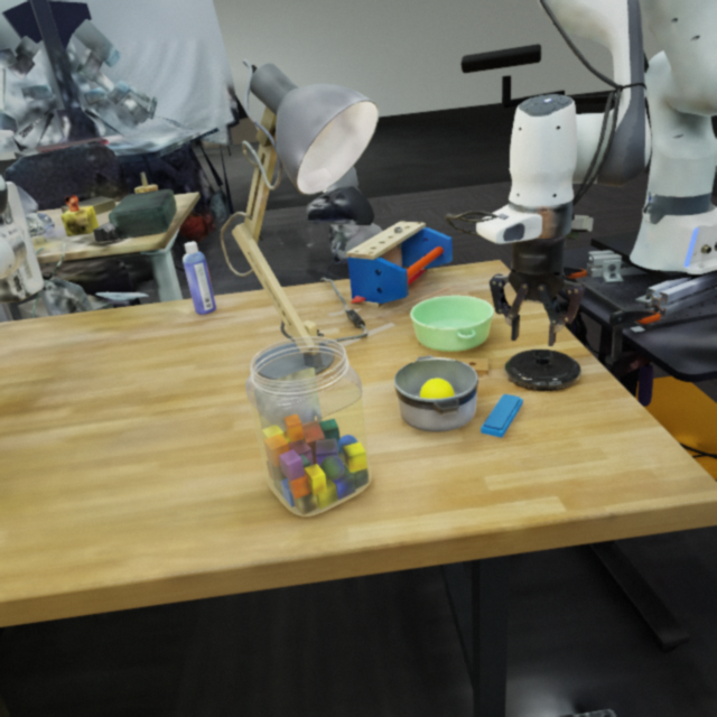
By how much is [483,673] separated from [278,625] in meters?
0.62

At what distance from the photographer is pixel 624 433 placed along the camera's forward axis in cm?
81.8

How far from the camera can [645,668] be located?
1.30 m

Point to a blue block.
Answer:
(511, 406)

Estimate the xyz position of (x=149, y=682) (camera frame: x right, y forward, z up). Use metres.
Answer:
(-0.492, 1.386, -0.764)

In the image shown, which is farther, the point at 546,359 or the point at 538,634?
the point at 538,634

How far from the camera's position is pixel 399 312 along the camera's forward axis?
1.27 m

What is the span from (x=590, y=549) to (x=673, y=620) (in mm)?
248

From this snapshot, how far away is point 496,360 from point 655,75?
59.7 cm

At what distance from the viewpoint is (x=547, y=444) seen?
0.81m

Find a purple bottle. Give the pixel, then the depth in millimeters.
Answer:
(197,292), 1335 millimeters

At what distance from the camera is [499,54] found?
131.1cm

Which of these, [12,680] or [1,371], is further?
[12,680]

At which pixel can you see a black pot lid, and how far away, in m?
(559, 368), 0.949 m

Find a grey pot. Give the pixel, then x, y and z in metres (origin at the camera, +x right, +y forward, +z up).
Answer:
[411, 413], at (0.078, 0.861, -0.081)

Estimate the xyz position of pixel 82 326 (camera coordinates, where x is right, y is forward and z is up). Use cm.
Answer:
(-64.4, 137.2, 7.4)

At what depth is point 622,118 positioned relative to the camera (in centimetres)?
80.0

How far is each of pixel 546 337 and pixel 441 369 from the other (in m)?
0.27

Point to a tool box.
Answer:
(375,263)

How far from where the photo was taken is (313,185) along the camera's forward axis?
854mm

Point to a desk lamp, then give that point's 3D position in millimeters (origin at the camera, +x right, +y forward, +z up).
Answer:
[326,132], at (-47, 864, 331)

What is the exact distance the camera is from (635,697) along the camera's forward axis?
49.06 inches
